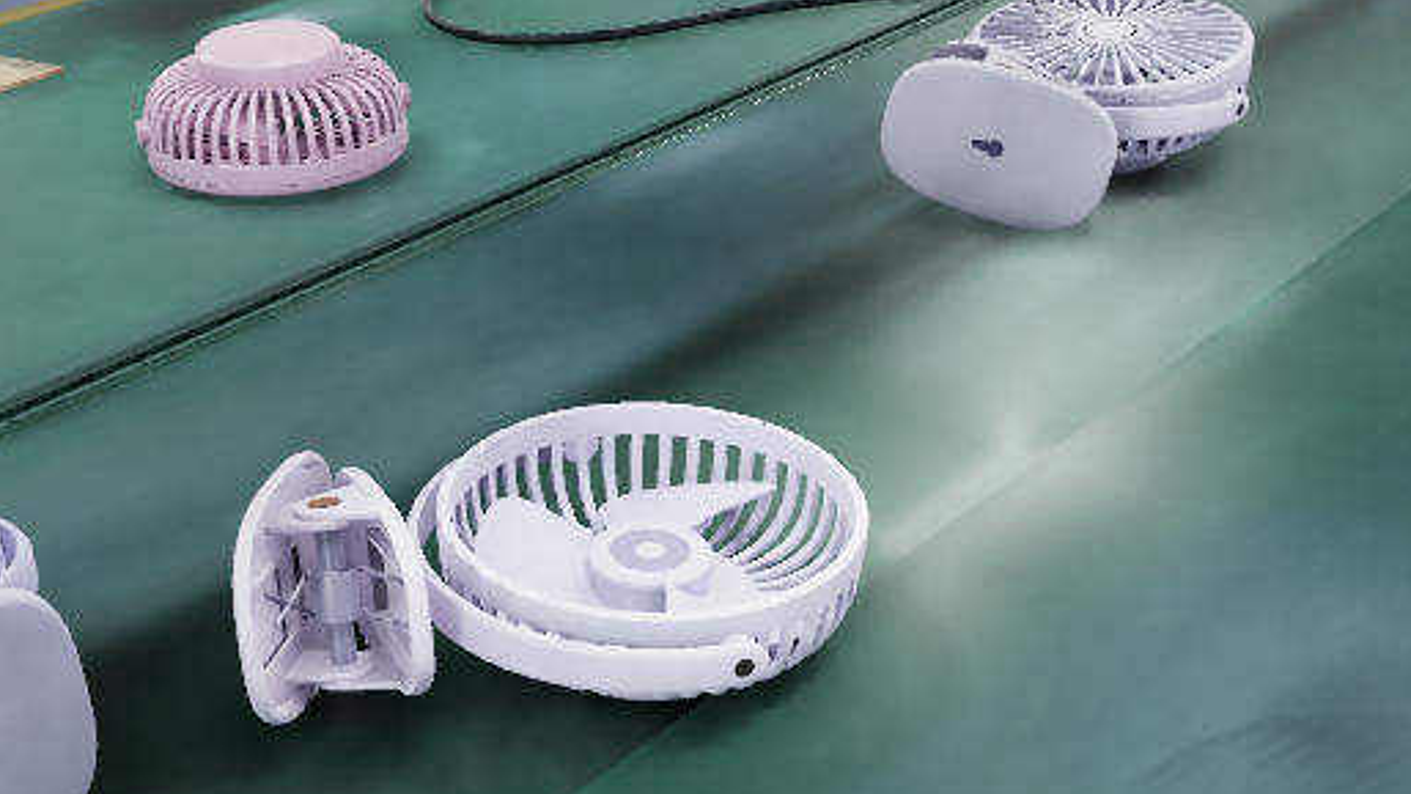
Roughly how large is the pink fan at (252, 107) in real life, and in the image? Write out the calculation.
True span ~ 13.8 cm
Edges: (146, 107), (411, 107)
Apparent span = 411 - 146 = 265 px
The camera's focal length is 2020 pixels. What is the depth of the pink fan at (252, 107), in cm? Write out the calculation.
Depth = focal length * true span / apparent span = 2020 * 13.8 / 265 = 105.2 cm
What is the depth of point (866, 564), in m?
0.726
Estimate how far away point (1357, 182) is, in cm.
101.5
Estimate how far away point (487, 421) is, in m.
0.829
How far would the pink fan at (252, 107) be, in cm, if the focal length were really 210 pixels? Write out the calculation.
Depth = focal length * true span / apparent span = 210 * 13.8 / 265 = 10.9 cm
